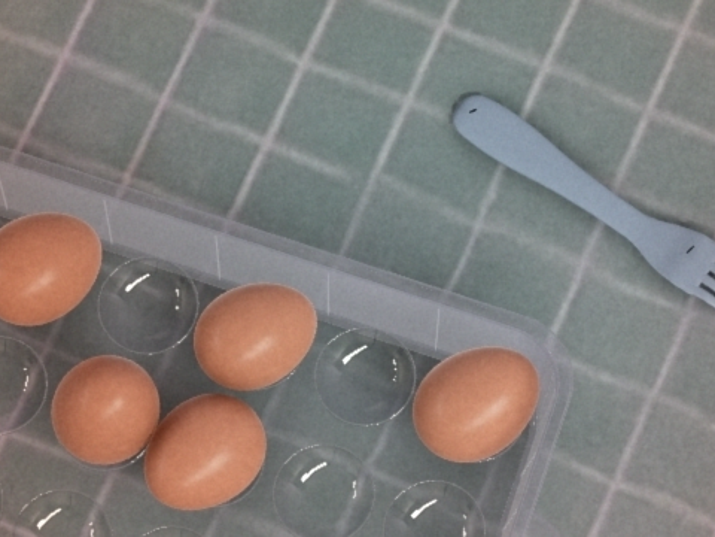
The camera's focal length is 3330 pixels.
### I'd like the distance from the camera to the brown egg at <43, 264>.
4.4 feet

### How far apart are the brown egg at <43, 264> and the blue fork at <674, 246> in real space, point to point?
0.9 feet

### Is the blue fork at <674, 246> more distant from the camera than 10 feet? Yes or no?
no

### What depth does the camera see point <55, 433> at?
4.4 feet

### What's the distance from my viewpoint to point <292, 133>?
4.6 feet

